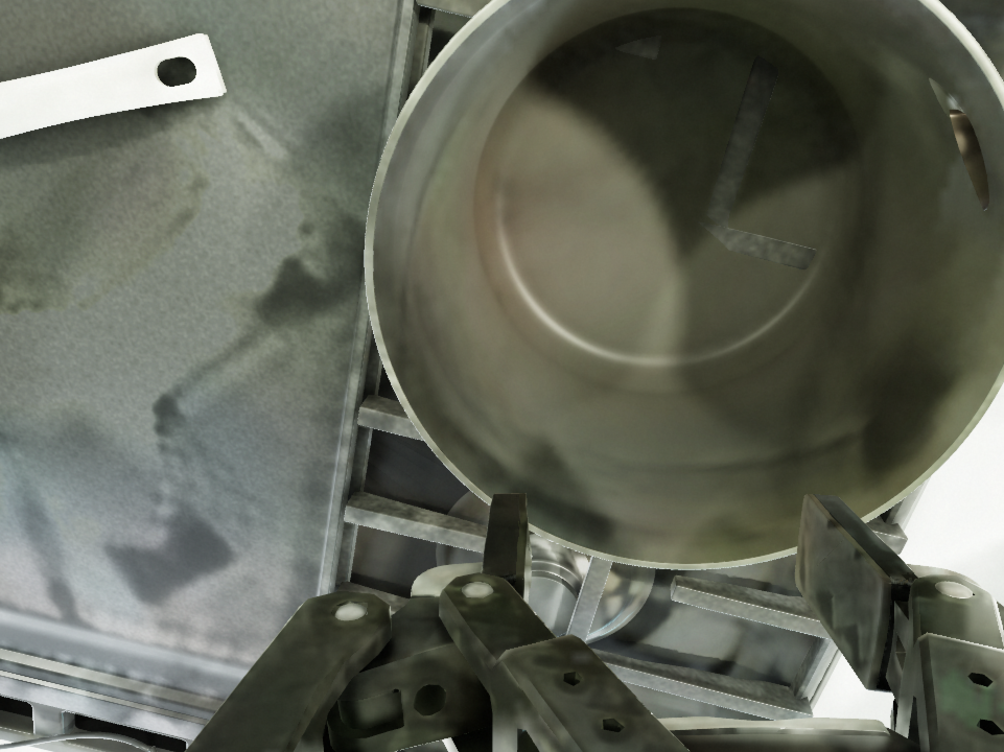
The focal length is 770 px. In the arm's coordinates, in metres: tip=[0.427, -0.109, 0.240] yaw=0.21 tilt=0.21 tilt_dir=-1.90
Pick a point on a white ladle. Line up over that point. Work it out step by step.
White ladle: pixel (61, 106)
Where the gripper would land: (636, 291)
Offset right in the picture ≈ -0.224 m
Offset up in the picture ≈ 0.067 m
Picture right, in the arm's axes = (cos(yaw), sin(yaw)) = (cos(0.21), sin(0.21)) = (0.978, 0.208)
Picture up, in the arm's axes = (-sin(yaw), cos(yaw)) = (-0.208, 0.978)
Move = offset right * picture right + offset up * picture up = -0.224 * (0.978, 0.208) + 0.067 * (-0.208, 0.978) = (-0.233, 0.019) m
Target = tip + move = (0.427, -0.109) + (-0.233, 0.019) = (0.194, -0.090) m
Length of the move = sqrt((-0.233)^2 + 0.019^2) = 0.234 m
Lined up before the move (within 0.02 m)? 0.234 >= 0.02, so no
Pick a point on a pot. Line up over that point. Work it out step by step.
Pot: pixel (913, 300)
Where the gripper would land: (636, 291)
Offset right in the picture ≈ 0.083 m
Offset up in the picture ≈ 0.023 m
Picture right, in the arm's axes = (cos(yaw), sin(yaw)) = (cos(0.21), sin(0.21)) = (0.978, 0.208)
Picture up, in the arm's axes = (-sin(yaw), cos(yaw)) = (-0.208, 0.978)
Move = offset right * picture right + offset up * picture up = 0.083 * (0.978, 0.208) + 0.023 * (-0.208, 0.978) = (0.076, 0.040) m
Target = tip + move = (0.427, -0.109) + (0.076, 0.040) = (0.503, -0.069) m
Length of the move = sqrt(0.076^2 + 0.040^2) = 0.086 m
Lined up before the move (within 0.02 m)? 0.086 >= 0.02, so no
